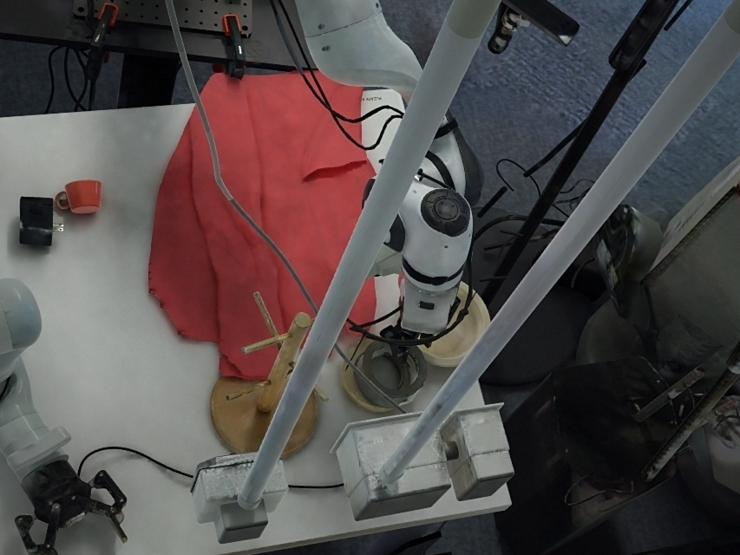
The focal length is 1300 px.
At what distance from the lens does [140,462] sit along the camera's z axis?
1918 mm

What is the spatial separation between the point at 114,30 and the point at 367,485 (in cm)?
100.1

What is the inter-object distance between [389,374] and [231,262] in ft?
1.01

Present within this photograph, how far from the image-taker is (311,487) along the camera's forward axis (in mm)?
1950

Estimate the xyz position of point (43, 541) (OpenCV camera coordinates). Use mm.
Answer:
(-461, 374, 1838)

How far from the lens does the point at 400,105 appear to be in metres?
2.29

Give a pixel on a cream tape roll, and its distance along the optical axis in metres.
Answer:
[348, 382], 2.021 metres

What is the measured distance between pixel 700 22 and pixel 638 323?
44.55 inches

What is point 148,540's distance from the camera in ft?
6.14

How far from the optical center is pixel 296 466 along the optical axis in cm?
196.9

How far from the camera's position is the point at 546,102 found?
10.802 ft

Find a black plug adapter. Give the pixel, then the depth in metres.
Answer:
(41, 227), 1.982 metres

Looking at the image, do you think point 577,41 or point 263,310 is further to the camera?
point 577,41

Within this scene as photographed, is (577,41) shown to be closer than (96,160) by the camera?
No

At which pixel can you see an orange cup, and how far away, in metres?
(82,197), 2.023 metres

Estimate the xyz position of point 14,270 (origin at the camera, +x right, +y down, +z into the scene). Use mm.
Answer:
(-547, -10, 1998)

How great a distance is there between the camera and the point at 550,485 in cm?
248.9

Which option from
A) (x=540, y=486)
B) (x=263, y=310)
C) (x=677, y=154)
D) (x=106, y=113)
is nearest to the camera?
(x=263, y=310)

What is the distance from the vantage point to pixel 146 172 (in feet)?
6.96

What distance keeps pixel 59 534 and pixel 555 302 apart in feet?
4.88
